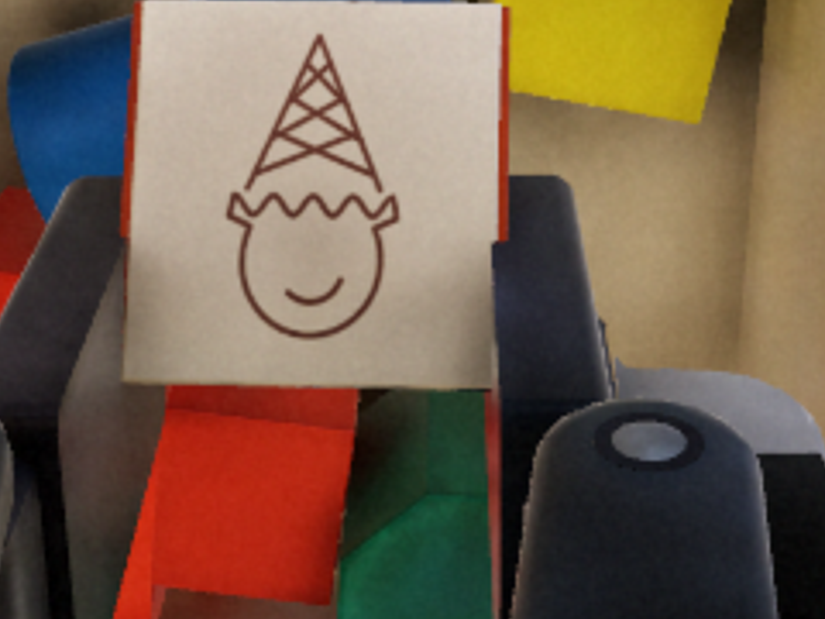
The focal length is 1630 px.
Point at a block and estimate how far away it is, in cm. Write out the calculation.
Pixel: (342, 252)
Edge pixels: (310, 388), (319, 0)
Span in the image = sqrt((319 - 310)^2 + (388 - 0)^2) = 388 px
Physical span: about 2.8 cm
Depth = focal length * physical span / span in the image = 1630 * 2.8 / 388 = 11.8 cm
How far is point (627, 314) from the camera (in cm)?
24.9
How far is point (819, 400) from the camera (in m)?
0.198
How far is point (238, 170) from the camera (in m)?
0.116
